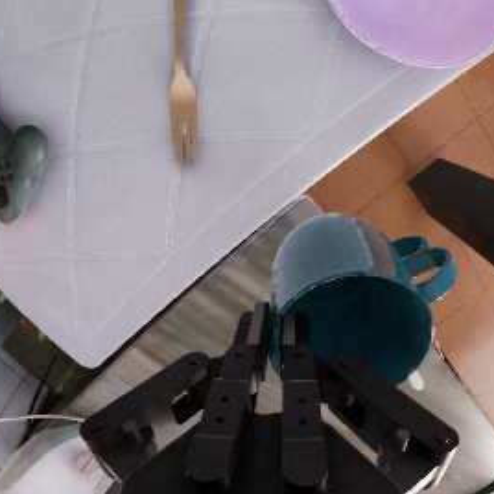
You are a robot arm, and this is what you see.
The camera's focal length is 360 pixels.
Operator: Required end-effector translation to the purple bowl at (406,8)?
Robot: In gripper coordinates, the offset from the fingertips to the purple bowl at (406,8) is 0.104 m right, 0.197 m up and 0.168 m forward.
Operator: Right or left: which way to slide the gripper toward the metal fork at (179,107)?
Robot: The metal fork is positioned to the gripper's left.
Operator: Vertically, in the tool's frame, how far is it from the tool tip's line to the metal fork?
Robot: To bring the jaws onto the metal fork vertically in the wrist view, the gripper should travel 0.106 m up.
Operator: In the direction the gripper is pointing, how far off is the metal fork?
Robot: In the gripper's forward direction, the gap from the tips to the metal fork measures 0.159 m.
